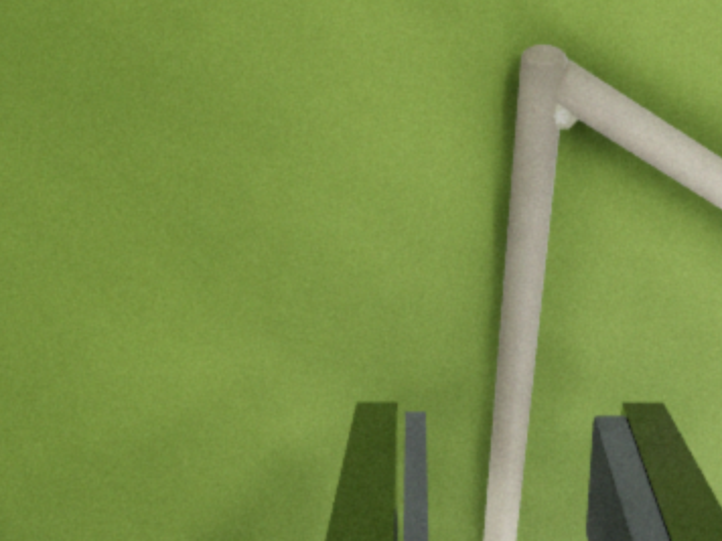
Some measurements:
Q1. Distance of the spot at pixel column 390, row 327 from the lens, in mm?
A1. 143 millimeters

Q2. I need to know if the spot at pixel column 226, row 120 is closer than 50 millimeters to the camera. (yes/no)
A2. No

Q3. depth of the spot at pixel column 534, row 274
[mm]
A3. 131 millimeters

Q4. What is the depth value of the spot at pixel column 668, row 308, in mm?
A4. 140 millimeters

